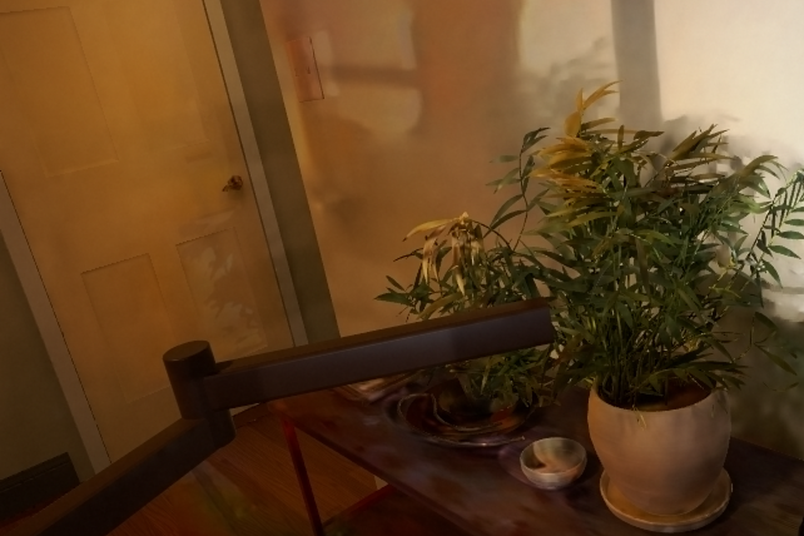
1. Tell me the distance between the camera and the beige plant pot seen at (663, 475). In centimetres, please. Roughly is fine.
Roughly 85 cm
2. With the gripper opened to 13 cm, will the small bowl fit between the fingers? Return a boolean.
True
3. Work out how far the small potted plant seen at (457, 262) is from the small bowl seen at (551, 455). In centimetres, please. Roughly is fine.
Roughly 31 cm
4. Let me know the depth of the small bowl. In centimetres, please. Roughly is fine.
Roughly 107 cm
